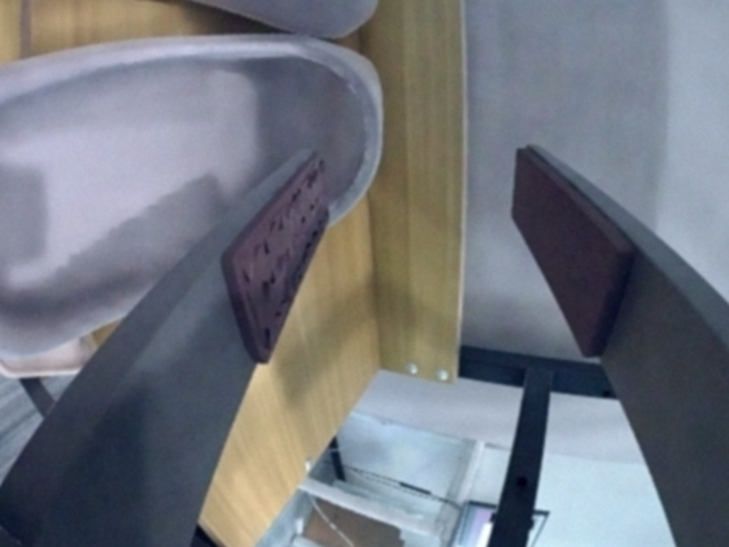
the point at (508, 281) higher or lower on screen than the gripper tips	lower
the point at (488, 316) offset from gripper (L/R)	7.8 cm right
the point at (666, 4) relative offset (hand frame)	20.0 cm right, then 10.7 cm up, then 18.6 cm forward
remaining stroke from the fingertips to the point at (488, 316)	19.8 cm
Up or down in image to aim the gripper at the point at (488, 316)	down
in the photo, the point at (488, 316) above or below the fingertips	below
